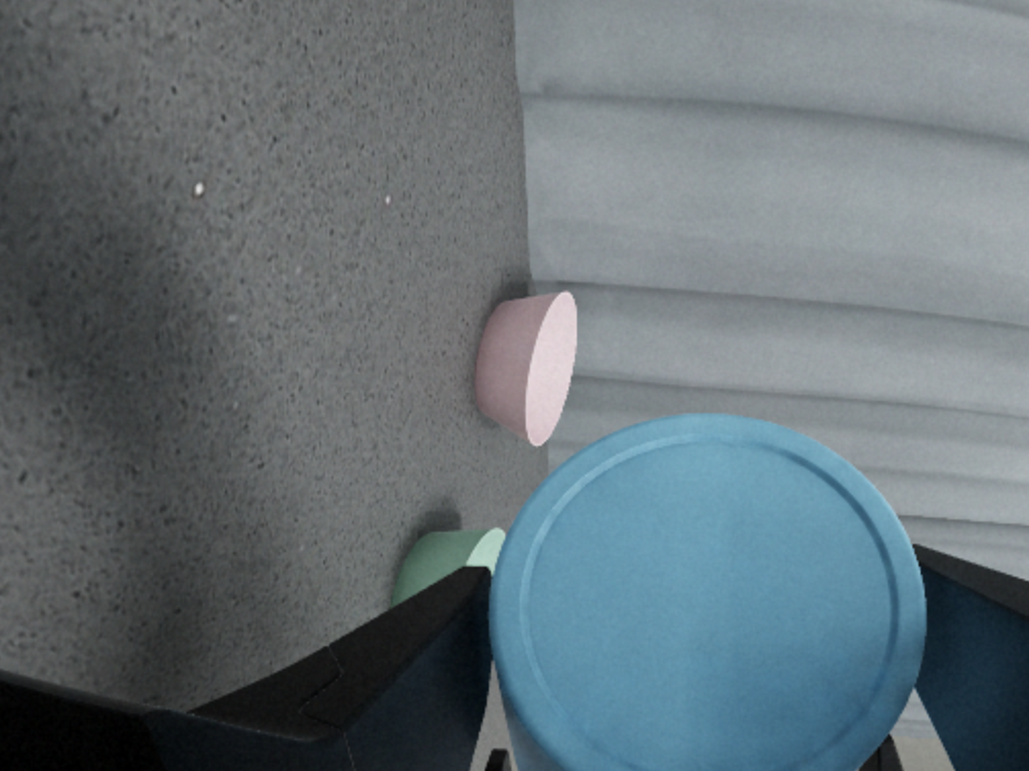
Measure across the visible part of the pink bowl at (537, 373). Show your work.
Actual size ~ 9.6 cm
Opposite edges: (508, 429), (541, 296)
Size in pixels = sqrt((541 - 508)**2 + (429 - 296)**2) = 137 px
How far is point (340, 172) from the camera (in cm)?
29.2
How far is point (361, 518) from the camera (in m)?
0.37
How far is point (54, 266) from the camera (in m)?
0.16
